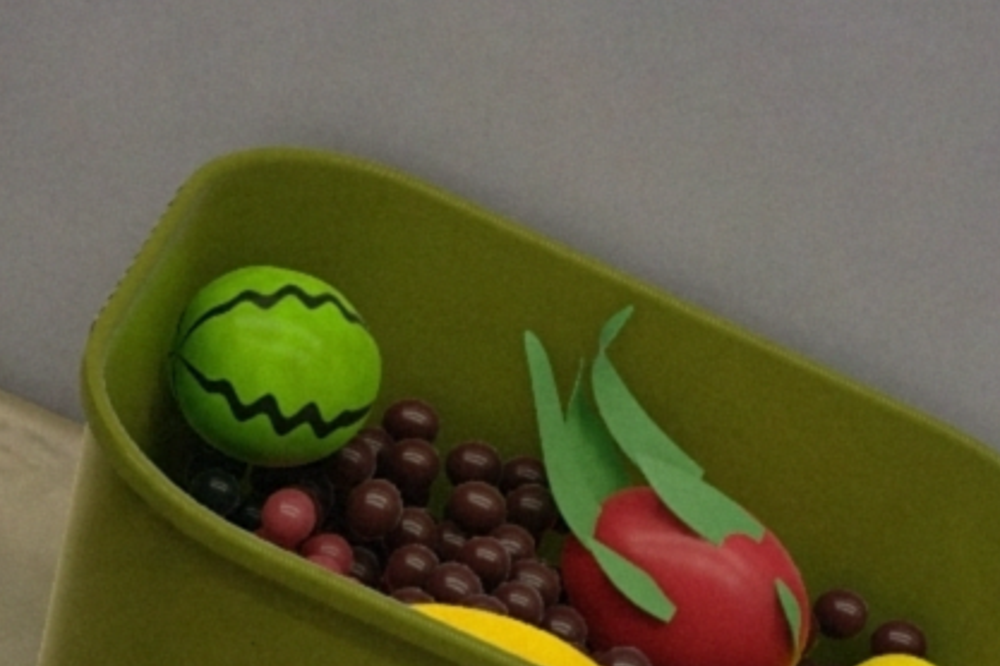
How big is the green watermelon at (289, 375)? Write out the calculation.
True span ≈ 7.8 cm
Opposite edges: (177, 320), (368, 415)
Span in pixels = √((368 − 177)² + (415 − 320)²) = 213 px
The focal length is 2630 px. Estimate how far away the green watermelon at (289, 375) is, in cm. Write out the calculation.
Distance = focal length × true span ÷ span in pixels = 2630 × 7.8 ÷ 213 = 96.3 cm
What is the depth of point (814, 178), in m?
0.99
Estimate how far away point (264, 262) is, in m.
1.00
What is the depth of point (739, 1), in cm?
96.1
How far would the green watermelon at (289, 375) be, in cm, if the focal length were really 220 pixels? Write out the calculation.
Distance = focal length × true span ÷ span in pixels = 220 × 7.8 ÷ 213 = 8.1 cm
